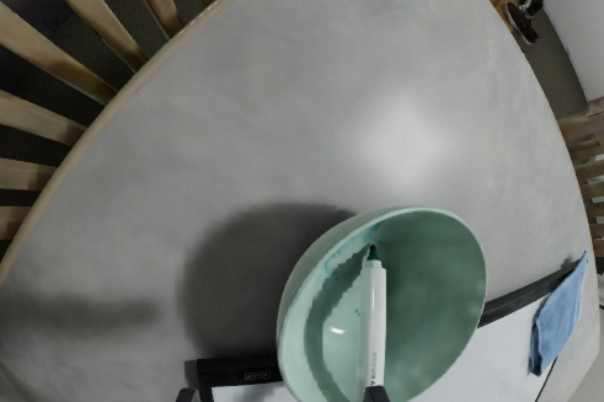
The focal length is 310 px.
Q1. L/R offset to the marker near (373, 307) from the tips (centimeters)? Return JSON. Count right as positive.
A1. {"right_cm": 6.1}

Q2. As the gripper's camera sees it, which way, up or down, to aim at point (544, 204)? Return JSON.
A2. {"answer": "up"}

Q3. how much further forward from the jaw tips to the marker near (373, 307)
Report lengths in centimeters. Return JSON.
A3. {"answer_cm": 8.0}

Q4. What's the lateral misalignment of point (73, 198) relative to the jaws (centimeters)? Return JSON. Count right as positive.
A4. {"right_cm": -14.6}

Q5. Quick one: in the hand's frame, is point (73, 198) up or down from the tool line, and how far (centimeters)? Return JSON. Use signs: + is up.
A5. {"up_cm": 7.1}

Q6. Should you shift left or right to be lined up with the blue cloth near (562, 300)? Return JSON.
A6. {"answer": "right"}

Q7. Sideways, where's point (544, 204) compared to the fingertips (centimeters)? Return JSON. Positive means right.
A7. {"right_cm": 32.8}

